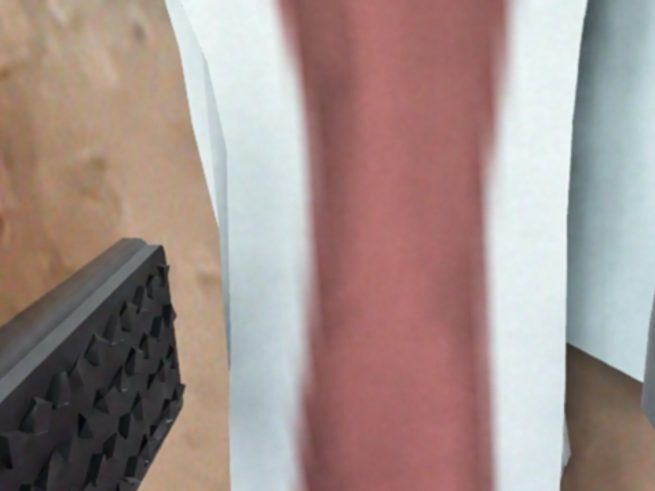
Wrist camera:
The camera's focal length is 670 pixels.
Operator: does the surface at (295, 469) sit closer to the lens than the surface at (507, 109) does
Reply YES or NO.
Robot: NO
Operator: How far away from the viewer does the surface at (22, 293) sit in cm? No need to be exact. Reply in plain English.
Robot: Looks like 19 centimeters.
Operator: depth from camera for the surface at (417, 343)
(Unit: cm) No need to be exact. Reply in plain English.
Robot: Roughly 10 centimeters from the viewpoint.
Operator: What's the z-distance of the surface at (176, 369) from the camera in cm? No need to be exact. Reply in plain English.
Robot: Somewhere near 10 centimeters.
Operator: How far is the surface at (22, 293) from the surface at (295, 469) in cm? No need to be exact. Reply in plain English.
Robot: Best guess: 11 centimeters.
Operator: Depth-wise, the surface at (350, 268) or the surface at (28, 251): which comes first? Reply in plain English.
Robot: The surface at (350, 268) is nearer.
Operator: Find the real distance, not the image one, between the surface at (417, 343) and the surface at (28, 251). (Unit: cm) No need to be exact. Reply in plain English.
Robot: Somewhere around 12 centimeters.
